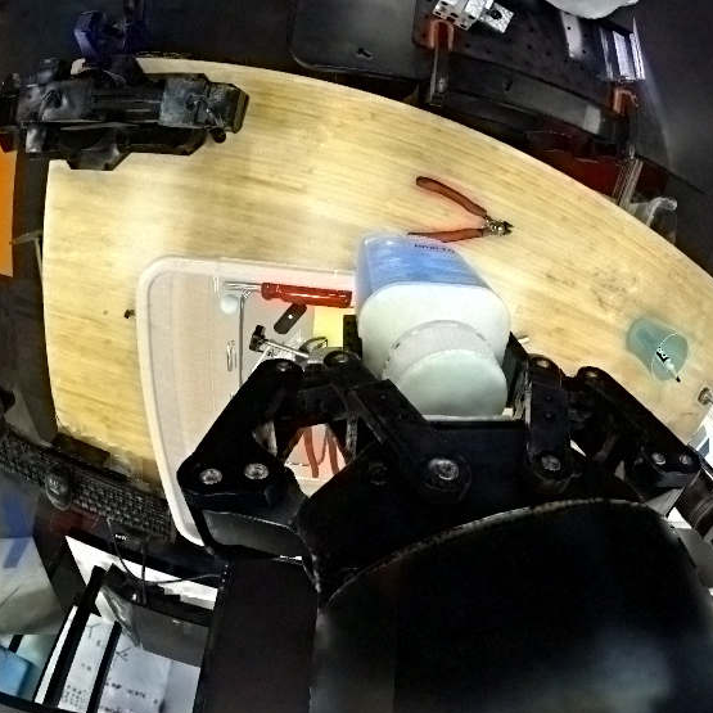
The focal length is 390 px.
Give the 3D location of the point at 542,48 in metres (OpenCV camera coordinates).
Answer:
(0.225, -0.373, 0.331)

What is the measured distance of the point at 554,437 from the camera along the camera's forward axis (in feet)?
0.283

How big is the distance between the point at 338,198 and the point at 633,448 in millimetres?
393

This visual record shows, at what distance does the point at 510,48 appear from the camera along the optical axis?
1.100ft

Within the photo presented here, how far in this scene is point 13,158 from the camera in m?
0.972

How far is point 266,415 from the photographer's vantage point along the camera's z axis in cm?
10.0

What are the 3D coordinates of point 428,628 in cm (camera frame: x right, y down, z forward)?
(0.8, 3.1, 3.6)

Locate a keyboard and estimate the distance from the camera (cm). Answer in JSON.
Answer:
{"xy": [22, 463], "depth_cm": 52.5}

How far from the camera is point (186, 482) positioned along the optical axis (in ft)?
0.245

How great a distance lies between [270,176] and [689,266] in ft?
2.026

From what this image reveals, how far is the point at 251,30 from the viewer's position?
2.894 ft

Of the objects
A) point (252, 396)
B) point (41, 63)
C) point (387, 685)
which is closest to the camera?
point (387, 685)

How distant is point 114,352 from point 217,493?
1.758ft

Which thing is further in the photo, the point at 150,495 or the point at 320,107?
the point at 150,495

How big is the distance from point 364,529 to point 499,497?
0.100 feet

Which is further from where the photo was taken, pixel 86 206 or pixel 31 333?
pixel 31 333

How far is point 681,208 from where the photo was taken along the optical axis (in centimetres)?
110.9

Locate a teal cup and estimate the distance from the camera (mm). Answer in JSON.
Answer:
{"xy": [646, 343], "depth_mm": 441}

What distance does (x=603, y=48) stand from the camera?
309 millimetres
